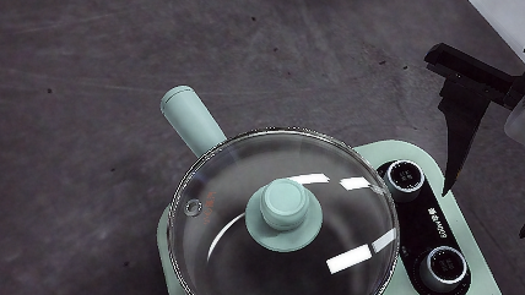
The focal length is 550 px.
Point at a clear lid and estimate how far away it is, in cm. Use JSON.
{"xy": [263, 253], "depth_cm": 34.9}
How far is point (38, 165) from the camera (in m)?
0.555
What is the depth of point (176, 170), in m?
0.556
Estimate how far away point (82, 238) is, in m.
0.522
